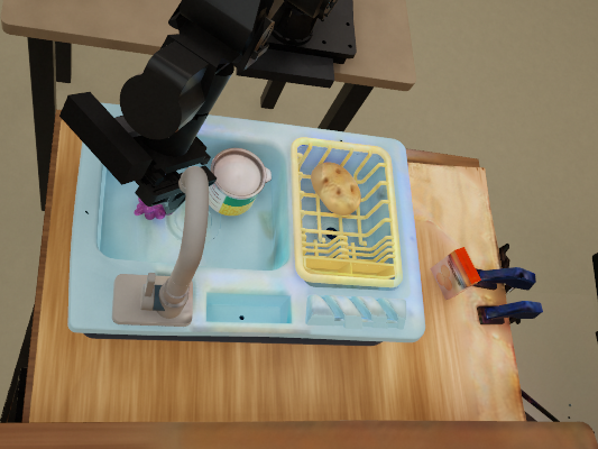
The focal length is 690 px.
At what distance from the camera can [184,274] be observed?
588 millimetres

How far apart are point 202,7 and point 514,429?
1.772 ft

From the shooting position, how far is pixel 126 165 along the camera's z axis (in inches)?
23.51

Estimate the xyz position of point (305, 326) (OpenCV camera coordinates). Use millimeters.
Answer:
(7, 109, 741)

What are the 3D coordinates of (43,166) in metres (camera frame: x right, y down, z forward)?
(-0.509, -0.115, 1.379)

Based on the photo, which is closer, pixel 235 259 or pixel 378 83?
pixel 235 259

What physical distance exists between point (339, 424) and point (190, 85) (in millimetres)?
363

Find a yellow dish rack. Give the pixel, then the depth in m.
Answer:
(367, 267), 0.804 m

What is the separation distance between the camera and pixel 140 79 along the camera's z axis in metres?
0.566

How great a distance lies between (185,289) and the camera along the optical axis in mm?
628

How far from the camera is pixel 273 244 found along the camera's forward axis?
83.0cm

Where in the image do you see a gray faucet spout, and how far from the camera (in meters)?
(158, 301), 0.662 meters

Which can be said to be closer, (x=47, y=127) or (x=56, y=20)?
(x=56, y=20)

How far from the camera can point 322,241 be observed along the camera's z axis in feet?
2.719

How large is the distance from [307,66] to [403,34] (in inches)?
8.17

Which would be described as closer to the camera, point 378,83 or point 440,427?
point 440,427

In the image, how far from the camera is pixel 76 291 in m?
0.684

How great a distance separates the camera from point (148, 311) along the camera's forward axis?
688mm

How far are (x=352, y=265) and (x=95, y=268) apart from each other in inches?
11.15
